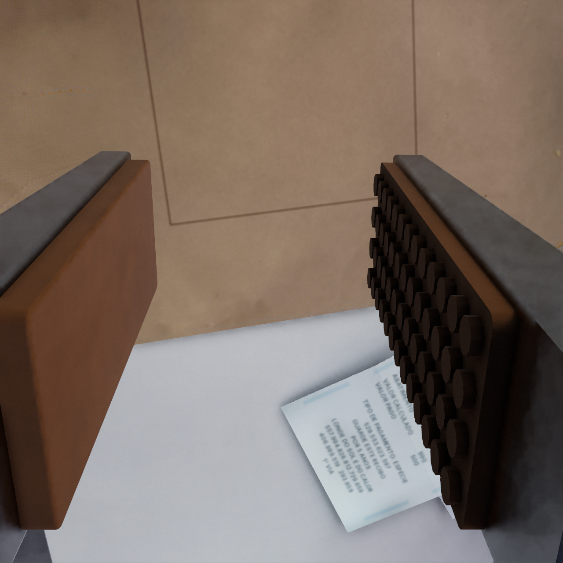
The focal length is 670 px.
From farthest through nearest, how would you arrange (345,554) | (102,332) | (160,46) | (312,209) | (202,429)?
(345,554)
(202,429)
(312,209)
(160,46)
(102,332)

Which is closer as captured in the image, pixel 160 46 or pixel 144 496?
pixel 160 46

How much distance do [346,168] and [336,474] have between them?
0.157m

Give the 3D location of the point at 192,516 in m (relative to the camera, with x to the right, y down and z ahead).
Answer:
(-0.046, 0.120, 0.344)

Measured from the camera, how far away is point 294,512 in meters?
0.357

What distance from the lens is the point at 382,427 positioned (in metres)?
0.338

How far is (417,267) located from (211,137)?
0.232m

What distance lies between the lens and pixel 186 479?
33.8cm

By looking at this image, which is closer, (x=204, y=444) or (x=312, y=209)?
(x=312, y=209)

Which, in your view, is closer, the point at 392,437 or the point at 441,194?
the point at 441,194

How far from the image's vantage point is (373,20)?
28.9cm

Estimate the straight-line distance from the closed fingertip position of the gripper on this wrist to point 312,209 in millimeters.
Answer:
212

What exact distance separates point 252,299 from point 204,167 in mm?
66

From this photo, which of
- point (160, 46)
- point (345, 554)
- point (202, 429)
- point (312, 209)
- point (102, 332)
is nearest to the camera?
point (102, 332)

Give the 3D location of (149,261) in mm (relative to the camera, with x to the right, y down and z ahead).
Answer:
(-19, -3, 97)

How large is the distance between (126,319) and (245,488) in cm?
28.5

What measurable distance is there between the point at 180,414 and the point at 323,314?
3.37 inches

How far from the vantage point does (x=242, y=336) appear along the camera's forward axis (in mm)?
325

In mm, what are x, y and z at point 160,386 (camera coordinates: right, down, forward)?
(-58, 50, 322)

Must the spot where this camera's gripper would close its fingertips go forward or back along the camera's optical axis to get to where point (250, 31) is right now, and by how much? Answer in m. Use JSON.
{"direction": "forward", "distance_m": 0.182}

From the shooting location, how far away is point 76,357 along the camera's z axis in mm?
60

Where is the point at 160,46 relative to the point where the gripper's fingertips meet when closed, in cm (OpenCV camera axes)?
(-4.7, -9.0, 17.8)

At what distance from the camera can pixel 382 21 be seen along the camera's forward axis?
0.950 feet

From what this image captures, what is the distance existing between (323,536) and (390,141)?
212mm

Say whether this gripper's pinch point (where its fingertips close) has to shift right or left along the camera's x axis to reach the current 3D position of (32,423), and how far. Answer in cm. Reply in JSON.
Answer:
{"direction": "left", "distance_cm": 1.6}

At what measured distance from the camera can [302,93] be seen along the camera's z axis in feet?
0.964

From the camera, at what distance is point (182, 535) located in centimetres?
34.6
